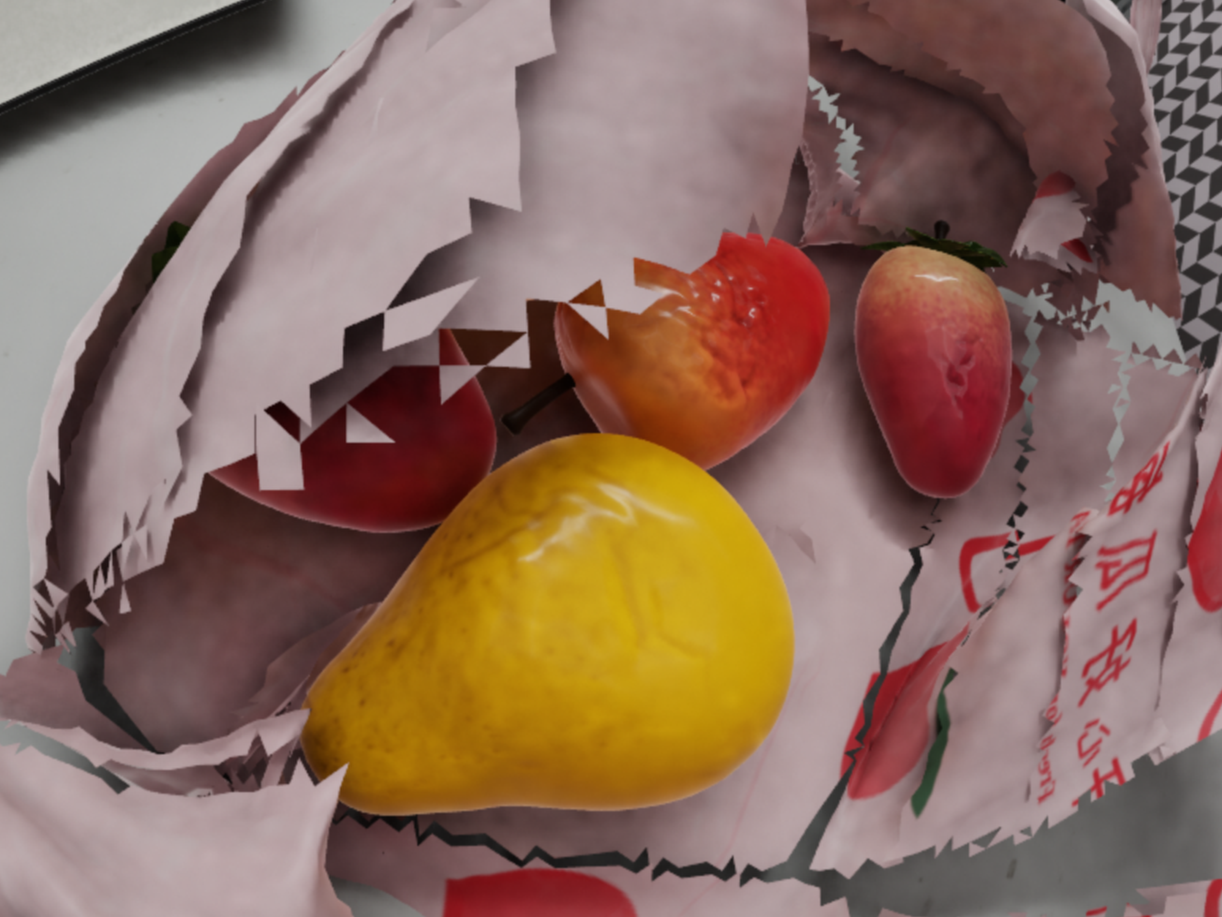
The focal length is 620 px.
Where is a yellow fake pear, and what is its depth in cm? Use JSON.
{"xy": [658, 581], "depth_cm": 8.6}
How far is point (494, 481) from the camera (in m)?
0.095
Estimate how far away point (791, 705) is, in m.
0.138
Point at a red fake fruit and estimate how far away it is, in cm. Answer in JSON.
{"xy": [935, 305], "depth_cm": 14.3}
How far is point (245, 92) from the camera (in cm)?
15.2
